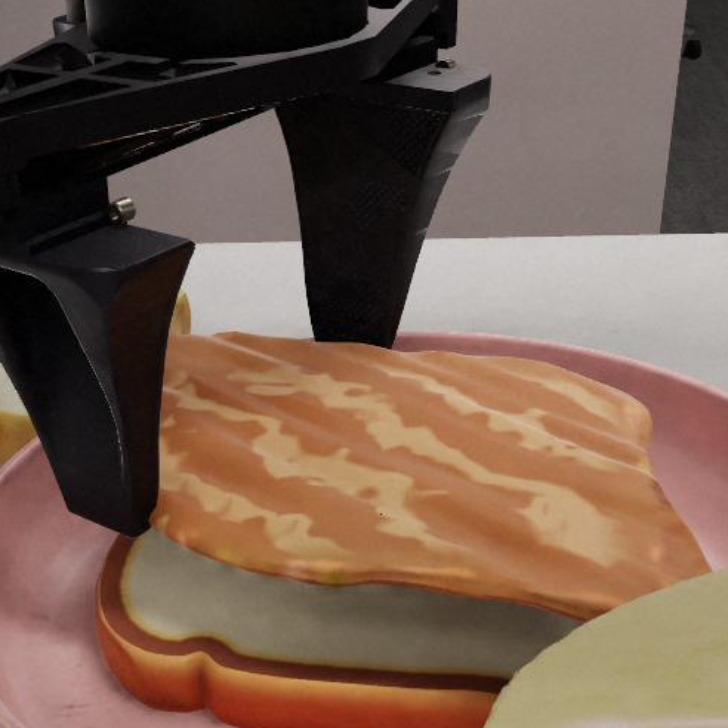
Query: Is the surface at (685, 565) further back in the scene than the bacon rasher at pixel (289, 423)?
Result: No
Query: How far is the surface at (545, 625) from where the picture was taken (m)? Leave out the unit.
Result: 0.274
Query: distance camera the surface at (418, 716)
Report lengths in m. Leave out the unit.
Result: 0.255
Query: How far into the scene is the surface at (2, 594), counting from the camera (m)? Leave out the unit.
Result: 0.292
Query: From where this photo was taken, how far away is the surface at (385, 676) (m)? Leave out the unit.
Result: 0.259
